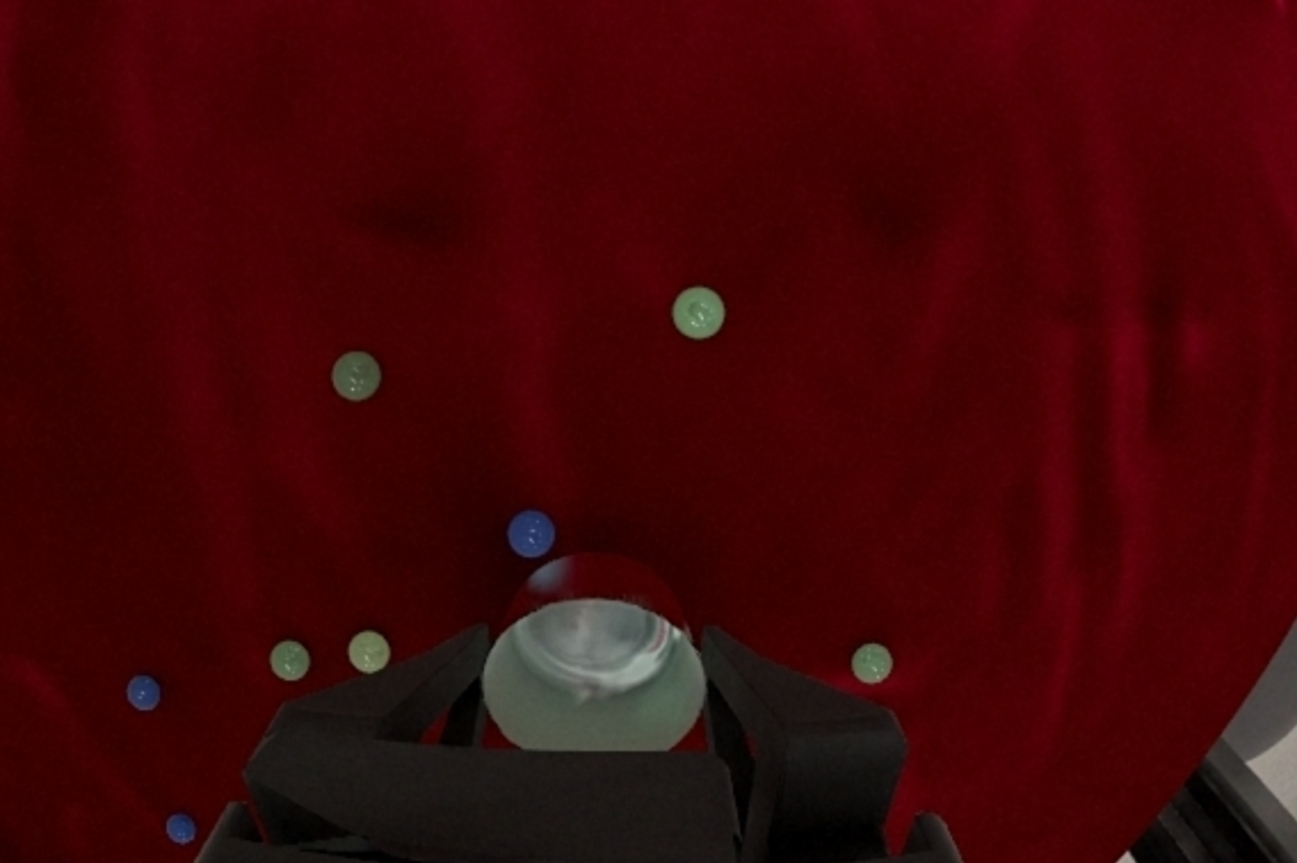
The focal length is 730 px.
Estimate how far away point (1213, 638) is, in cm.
24.1
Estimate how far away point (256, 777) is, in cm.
8.7
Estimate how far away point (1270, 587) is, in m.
0.23
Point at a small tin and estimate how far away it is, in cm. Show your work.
Pixel: (553, 658)
Endpoints: (489, 651), (698, 651)
Apparent size = 698 - 489 = 209 px
Actual size ≈ 5.1 cm
Depth = focal length · actual size / apparent size = 730 · 5.1 / 209 = 17.8 cm
